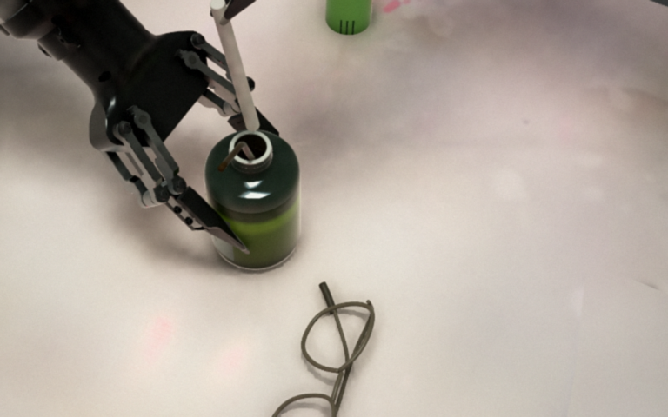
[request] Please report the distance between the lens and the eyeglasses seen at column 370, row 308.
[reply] 0.678 m.
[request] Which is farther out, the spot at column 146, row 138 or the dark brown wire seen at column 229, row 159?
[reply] The spot at column 146, row 138.
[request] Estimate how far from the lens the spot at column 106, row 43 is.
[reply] 0.618 m.
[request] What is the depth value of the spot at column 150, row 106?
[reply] 0.642 m.
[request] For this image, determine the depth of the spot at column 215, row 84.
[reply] 0.667 m.
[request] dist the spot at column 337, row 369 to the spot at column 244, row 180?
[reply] 0.127 m.
